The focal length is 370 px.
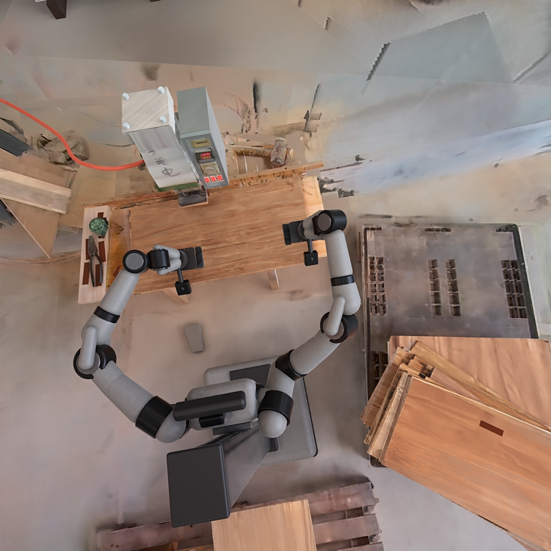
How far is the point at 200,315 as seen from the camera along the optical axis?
2060 mm

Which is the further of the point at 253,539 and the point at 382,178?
the point at 382,178

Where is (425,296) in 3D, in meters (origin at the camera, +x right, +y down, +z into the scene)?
(0.754, 0.107, 1.860)

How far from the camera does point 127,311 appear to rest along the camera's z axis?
6.891 feet

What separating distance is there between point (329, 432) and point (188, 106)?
157.3 centimetres

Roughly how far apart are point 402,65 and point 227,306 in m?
2.002

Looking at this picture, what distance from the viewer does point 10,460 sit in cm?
189.7

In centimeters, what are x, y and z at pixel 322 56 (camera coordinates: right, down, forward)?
(32.6, -153.0, 257.4)

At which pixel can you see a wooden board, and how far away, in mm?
(514, 472), 1285 mm

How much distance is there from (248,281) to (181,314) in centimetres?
41.7

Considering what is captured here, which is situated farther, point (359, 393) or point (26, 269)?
point (26, 269)

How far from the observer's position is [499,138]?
226.4cm

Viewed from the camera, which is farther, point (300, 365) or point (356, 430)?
point (356, 430)

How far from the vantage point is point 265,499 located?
175.6 centimetres

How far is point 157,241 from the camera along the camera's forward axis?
1.308 m

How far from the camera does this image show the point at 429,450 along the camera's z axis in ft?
4.351

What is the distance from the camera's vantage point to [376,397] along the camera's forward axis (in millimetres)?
1468

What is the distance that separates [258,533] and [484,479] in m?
0.799

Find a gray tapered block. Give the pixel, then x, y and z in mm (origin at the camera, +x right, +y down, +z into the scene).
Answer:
(196, 345), at (-420, 374, 1973)
